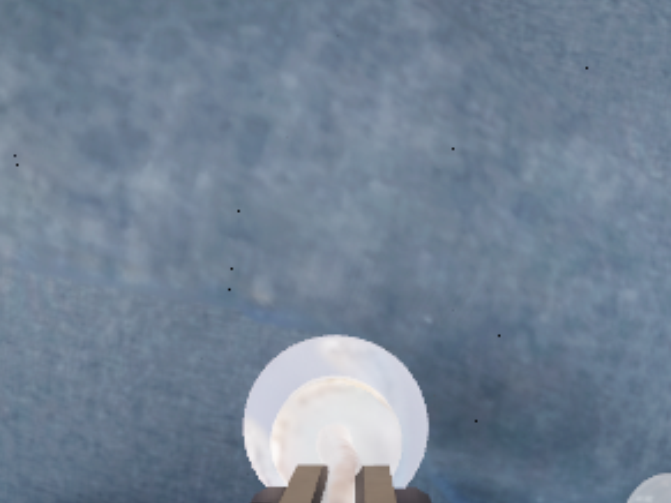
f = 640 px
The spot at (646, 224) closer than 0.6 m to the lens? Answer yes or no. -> yes
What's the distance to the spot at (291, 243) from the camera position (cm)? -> 34.2 cm
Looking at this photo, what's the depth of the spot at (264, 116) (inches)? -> 13.6 in
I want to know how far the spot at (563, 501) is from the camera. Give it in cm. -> 32.8 cm
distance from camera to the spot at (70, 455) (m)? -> 0.346 m
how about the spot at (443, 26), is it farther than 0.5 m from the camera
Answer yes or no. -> no
